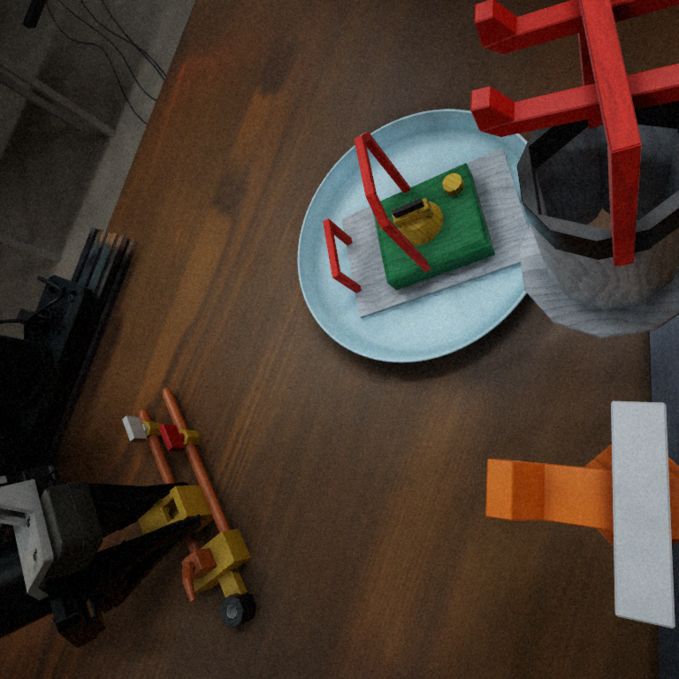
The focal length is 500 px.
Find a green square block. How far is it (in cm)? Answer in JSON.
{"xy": [441, 229], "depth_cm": 33.1}
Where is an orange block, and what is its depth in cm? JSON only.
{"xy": [195, 559], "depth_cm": 35.6}
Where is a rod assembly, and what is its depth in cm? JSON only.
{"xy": [204, 500], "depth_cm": 39.4}
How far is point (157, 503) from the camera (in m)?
0.383
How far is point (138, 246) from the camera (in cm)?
52.7
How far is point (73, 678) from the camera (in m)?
0.439
